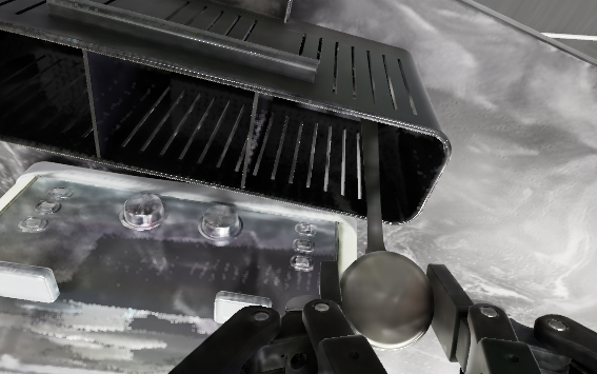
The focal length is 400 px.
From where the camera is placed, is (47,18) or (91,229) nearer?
(47,18)

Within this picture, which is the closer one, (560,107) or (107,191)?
(560,107)

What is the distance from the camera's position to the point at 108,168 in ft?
1.137

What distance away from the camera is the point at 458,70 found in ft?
0.882

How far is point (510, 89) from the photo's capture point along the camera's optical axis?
27.3 centimetres

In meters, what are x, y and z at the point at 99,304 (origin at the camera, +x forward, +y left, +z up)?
(0.243, 0.118, -0.071)

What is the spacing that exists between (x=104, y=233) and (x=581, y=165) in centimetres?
36.5

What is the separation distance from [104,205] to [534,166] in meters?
0.335

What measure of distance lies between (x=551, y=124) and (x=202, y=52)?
9.99 inches

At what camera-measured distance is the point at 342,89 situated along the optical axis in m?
0.190

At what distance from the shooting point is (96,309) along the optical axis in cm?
24.1

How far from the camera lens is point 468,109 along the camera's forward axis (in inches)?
11.20

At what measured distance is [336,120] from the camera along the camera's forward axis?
0.924 feet

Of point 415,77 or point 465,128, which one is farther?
point 465,128

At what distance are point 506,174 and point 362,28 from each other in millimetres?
168

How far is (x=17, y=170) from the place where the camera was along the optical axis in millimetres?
357

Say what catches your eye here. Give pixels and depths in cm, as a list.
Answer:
- short silver cylinder [399, 292]: 15.3 cm
- black cutlery holder [93, 45]: 16.8 cm

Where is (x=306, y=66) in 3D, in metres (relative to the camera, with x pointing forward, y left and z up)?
(0.185, -0.004, 0.056)
